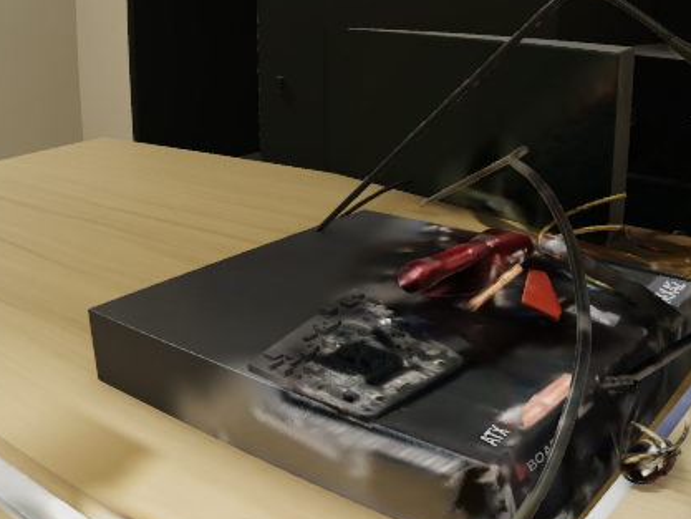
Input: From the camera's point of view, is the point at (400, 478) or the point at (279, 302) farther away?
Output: point at (279, 302)
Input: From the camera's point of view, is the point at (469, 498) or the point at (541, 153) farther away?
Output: point at (541, 153)
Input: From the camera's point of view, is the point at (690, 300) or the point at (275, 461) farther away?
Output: point at (690, 300)
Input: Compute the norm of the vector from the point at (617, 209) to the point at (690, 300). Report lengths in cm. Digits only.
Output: 26.3
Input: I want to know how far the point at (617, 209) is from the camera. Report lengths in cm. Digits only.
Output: 74.2
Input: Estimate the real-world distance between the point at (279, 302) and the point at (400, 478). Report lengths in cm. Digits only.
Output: 16.3
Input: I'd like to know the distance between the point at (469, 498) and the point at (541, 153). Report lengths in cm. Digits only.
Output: 47.9
